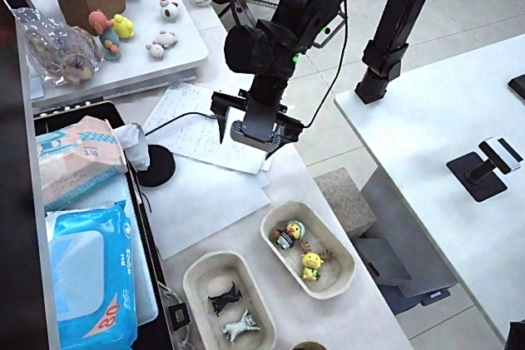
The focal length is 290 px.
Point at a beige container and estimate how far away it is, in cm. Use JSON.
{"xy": [213, 281], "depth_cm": 53.9}
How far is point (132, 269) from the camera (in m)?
0.418
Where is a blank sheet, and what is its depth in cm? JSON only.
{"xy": [199, 211], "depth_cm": 59.9}
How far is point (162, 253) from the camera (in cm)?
55.8
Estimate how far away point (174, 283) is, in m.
0.537
